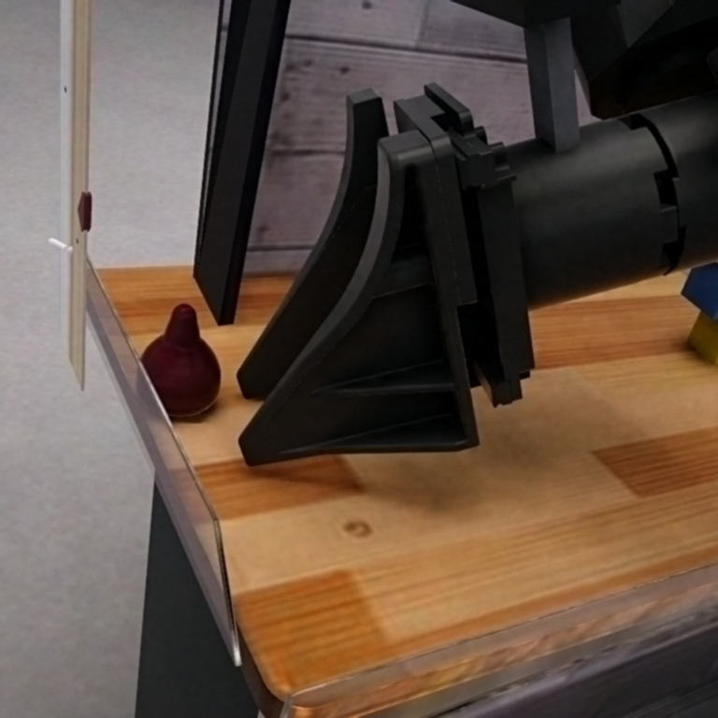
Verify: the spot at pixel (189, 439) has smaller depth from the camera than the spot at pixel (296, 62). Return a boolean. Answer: true
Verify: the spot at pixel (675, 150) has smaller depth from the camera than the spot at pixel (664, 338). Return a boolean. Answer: true
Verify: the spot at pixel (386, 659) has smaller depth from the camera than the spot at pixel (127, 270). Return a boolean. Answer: true
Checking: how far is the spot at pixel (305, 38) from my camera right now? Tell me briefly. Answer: It's 355 mm away.
